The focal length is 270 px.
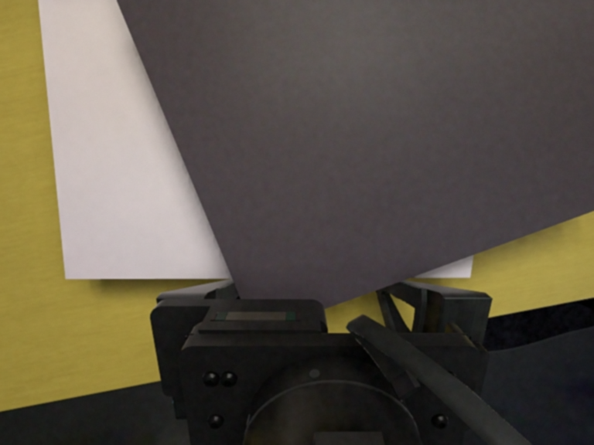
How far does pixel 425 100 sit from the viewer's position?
138 mm

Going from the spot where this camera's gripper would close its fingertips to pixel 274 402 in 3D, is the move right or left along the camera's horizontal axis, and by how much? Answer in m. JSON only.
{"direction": "left", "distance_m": 0.018}

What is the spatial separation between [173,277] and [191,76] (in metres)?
0.115

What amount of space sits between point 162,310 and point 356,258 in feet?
0.319

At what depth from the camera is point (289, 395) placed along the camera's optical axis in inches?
3.16

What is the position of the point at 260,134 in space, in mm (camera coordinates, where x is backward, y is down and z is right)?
(-140, -45, -19)

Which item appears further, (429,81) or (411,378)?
(429,81)

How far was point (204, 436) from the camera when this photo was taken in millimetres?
101

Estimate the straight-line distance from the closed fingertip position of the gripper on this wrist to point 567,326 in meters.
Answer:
1.306

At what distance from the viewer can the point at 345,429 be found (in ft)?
0.222

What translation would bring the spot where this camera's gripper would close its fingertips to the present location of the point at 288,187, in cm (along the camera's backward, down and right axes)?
(5.0, -6.3, -1.6)

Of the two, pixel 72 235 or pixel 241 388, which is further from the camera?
pixel 72 235

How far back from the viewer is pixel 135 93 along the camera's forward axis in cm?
15.4

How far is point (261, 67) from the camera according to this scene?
13.6cm

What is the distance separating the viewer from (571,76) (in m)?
0.137

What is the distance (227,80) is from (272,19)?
36mm

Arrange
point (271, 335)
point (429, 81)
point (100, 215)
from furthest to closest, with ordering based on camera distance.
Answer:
point (100, 215) > point (429, 81) > point (271, 335)

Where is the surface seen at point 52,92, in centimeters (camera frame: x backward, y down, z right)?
(-15.4, -7.4, -13.8)

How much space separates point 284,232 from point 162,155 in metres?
0.085

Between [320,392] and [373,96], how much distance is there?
0.431 ft

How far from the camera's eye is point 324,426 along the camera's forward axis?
6.9 cm

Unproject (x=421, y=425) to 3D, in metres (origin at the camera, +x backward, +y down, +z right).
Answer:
(-0.100, 0.074, 0.045)

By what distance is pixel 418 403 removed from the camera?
9.7cm

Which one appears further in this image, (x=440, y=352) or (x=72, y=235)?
(x=72, y=235)

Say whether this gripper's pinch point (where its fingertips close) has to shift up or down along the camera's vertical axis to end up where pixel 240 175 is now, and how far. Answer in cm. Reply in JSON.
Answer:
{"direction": "up", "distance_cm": 6.9}

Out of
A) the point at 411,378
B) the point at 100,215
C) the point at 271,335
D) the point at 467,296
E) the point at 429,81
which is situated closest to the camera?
the point at 411,378
